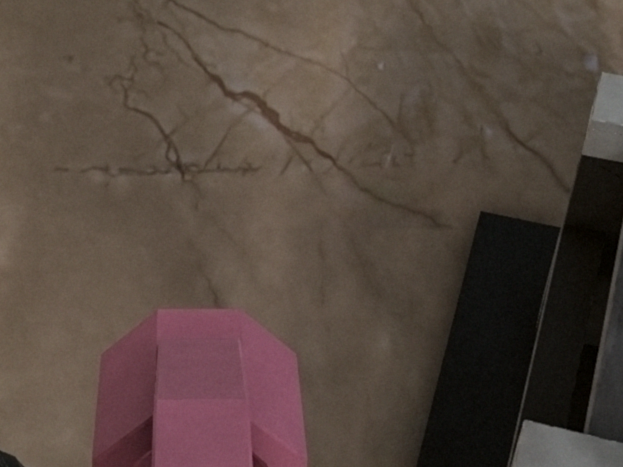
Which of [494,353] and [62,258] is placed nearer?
[494,353]

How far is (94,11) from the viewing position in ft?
1.690

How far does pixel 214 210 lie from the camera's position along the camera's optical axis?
0.468 m

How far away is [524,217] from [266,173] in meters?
0.099

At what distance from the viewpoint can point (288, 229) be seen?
1.517 feet

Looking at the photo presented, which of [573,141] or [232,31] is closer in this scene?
[573,141]

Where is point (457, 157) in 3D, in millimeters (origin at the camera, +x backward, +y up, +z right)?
(-471, 29, 55)

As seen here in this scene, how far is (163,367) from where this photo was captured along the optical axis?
12.4 cm

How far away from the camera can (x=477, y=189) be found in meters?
0.465

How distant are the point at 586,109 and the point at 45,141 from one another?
212 mm

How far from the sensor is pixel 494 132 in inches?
18.70

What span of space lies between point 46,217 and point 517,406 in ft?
0.635

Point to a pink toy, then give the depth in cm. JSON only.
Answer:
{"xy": [188, 393], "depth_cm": 11.6}

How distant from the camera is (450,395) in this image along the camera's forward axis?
1.357ft

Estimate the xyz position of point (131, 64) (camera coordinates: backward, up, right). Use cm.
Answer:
(-50.2, 6.9, -7.4)

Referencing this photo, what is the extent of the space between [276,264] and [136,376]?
0.324 m

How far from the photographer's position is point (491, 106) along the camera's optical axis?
0.480m
